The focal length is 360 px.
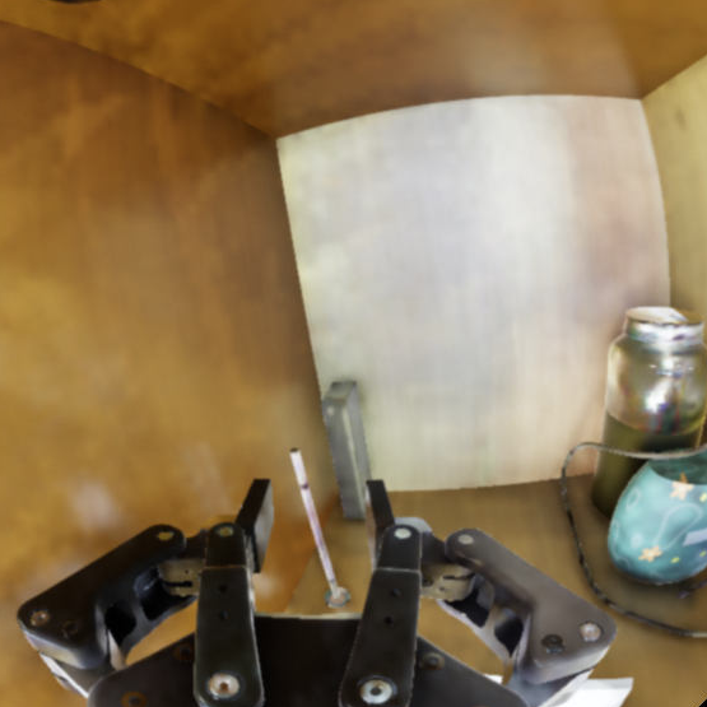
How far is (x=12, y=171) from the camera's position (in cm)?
6.4

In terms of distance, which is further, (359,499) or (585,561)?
(359,499)

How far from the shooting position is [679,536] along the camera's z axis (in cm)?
12.8

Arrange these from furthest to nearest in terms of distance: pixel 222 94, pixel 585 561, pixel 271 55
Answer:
pixel 585 561 > pixel 222 94 > pixel 271 55

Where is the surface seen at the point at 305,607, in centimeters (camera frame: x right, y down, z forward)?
(-3.3, 18.7, 21.4)

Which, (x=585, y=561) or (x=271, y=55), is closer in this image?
(x=271, y=55)

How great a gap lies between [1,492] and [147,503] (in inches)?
2.54

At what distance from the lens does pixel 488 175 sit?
242 millimetres

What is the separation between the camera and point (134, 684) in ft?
0.120

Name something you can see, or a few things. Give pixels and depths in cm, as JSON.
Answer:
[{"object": "cord", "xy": [663, 455], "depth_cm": 14.9}, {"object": "thin rod", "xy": [339, 595], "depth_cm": 21.7}, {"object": "grey box", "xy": [348, 461], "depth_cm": 29.0}]

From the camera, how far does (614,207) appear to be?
22.3 cm

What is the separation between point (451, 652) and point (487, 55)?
14.51 inches

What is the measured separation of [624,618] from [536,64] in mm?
367

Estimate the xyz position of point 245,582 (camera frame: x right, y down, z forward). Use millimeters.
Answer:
(-24, 53, 68)

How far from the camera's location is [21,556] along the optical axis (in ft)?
0.198

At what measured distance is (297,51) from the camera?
5.46 inches

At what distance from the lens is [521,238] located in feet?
0.824

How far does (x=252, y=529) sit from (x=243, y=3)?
20.1 cm
